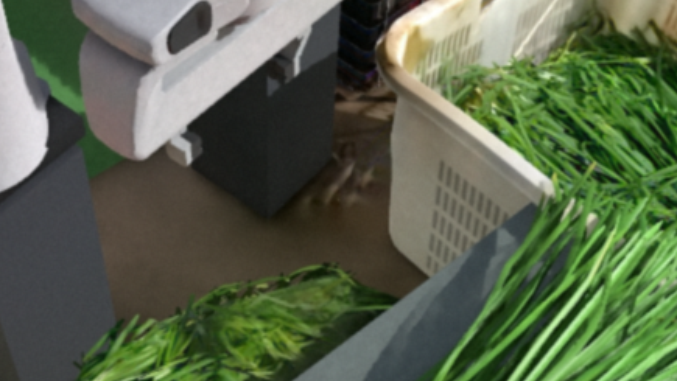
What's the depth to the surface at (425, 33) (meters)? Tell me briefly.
1.39 metres or so.
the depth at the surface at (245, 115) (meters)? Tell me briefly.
Estimated at 1.49 metres.
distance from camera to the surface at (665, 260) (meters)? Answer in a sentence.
That's 1.14 metres.
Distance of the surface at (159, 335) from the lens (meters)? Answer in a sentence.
It's 1.18 metres away.
